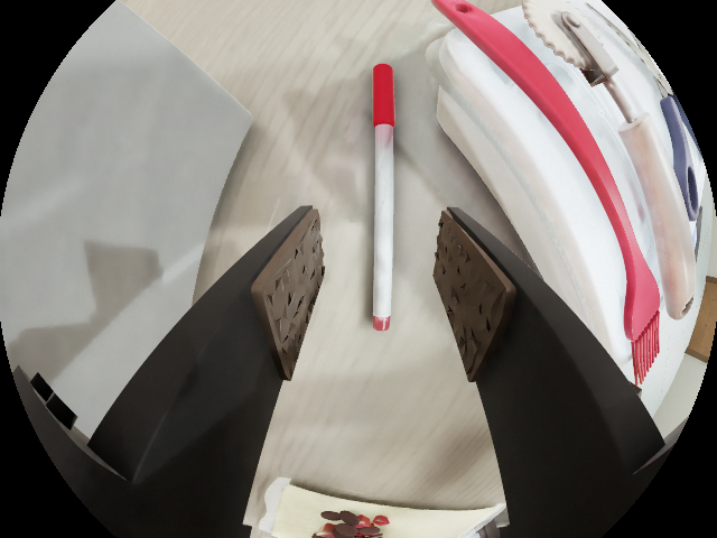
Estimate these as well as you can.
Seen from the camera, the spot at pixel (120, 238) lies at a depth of 6.2 cm.
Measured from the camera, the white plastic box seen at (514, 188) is 9.0 cm away.
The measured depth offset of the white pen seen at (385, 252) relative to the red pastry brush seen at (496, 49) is 6.7 cm.
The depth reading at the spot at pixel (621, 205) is 5.4 cm.
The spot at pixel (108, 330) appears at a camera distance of 6.4 cm.
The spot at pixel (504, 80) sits 6.0 cm from the camera.
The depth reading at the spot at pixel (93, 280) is 5.3 cm.
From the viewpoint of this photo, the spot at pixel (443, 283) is 7.0 cm away.
